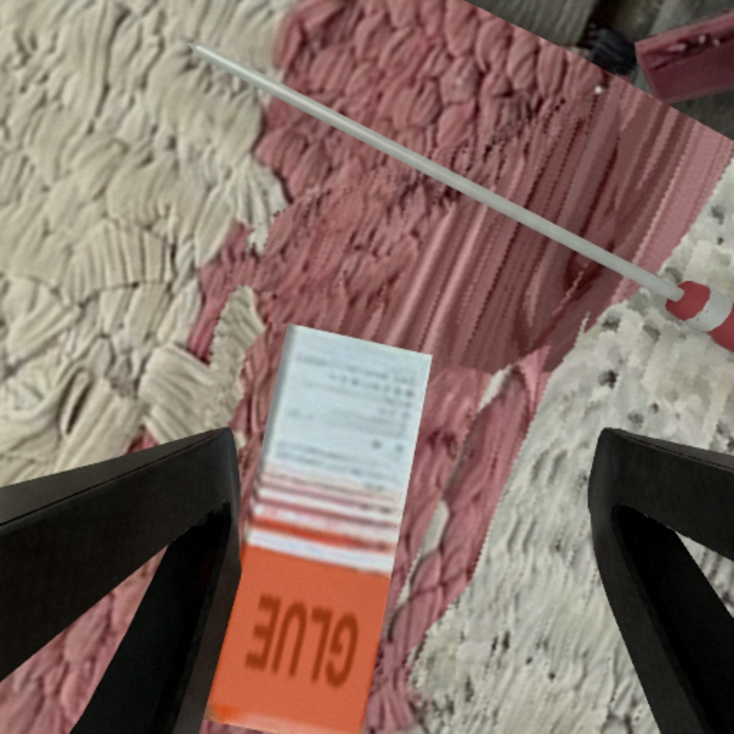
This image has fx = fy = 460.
Query: In the actual world, pixel (598, 145) is how far from the red handled screwdriver at (701, 298) in cm? Reply in plain English.
Result: Between pixel (598, 145) and the red handled screwdriver at (701, 298), the distance is 5.6 cm.
Query: What's the camera depth reading for pixel (598, 145) in cm? Reply in plain English.
Result: From the lens, pixel (598, 145) is about 14.1 cm away.
Query: Give me the range from the camera to the red handled screwdriver at (701, 298). Report lengths in cm. Reply in plain English.
Result: Relative to the camera, the red handled screwdriver at (701, 298) sits at a depth of 12.8 cm.
Query: Let me know the depth of pixel (169, 261). Report lengths in cm. Reply in plain English.
Result: Seen from the camera, pixel (169, 261) lies at a depth of 13.3 cm.
